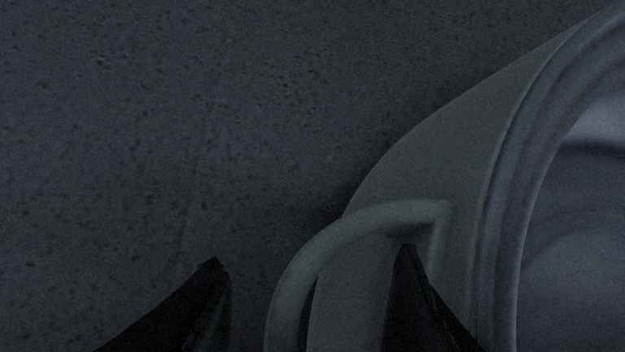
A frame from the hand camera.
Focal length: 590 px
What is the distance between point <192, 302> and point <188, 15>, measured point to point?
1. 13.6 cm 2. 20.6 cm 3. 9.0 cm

2.

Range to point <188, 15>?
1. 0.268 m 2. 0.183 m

1.

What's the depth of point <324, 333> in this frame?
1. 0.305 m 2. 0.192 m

2.

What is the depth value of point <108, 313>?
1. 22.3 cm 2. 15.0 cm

1.

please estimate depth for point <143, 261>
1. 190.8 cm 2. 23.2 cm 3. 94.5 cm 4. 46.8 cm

2.

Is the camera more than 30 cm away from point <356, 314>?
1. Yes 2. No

2.

